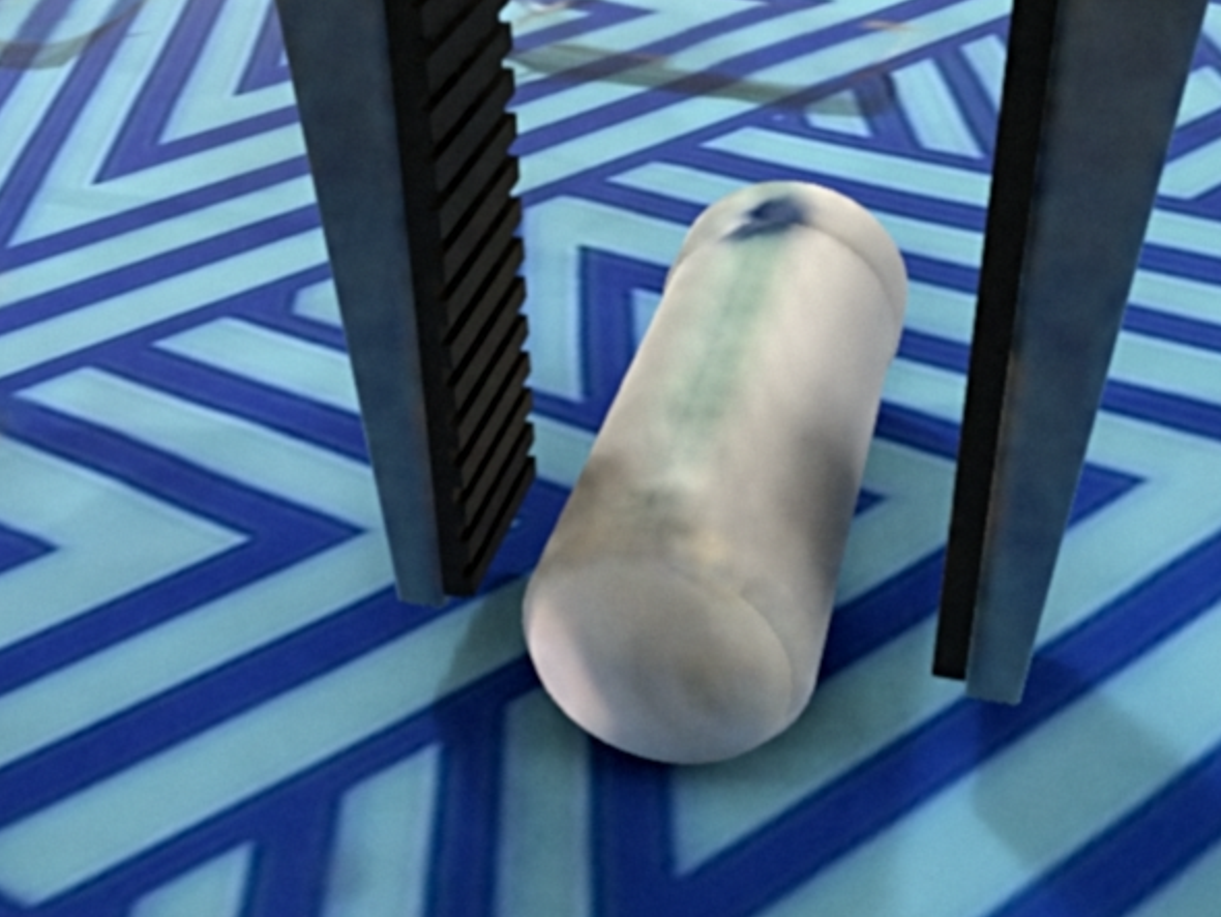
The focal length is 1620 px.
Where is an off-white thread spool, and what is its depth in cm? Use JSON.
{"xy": [688, 651], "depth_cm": 13.5}
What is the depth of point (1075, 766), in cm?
14.5
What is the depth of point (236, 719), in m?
0.153
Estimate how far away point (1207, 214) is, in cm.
23.1
